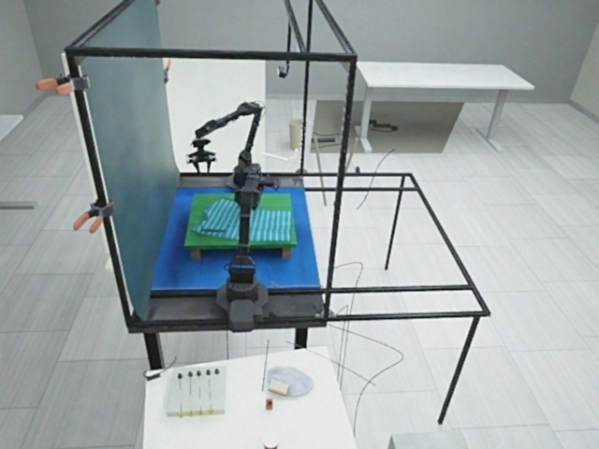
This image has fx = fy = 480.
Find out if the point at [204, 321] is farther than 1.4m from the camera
yes

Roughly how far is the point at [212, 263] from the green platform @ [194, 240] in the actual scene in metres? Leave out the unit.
0.13

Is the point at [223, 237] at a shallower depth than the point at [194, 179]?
yes

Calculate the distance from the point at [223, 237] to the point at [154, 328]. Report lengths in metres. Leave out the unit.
0.51

